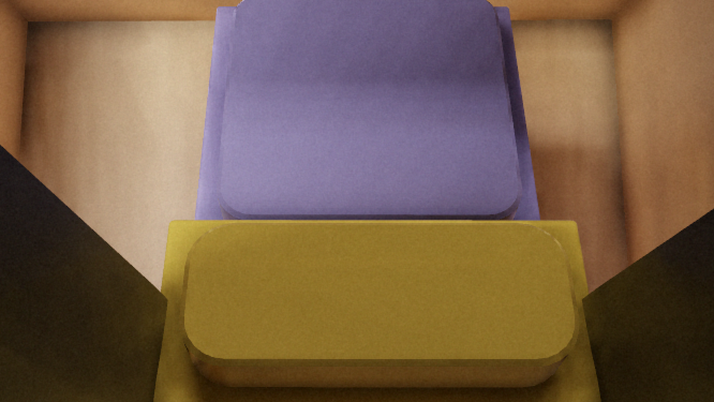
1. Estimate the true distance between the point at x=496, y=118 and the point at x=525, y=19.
Roughly 0.070 m
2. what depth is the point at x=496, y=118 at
Roughly 0.073 m
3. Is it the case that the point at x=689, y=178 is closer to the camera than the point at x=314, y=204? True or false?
False
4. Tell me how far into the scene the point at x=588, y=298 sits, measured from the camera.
Roughly 0.057 m
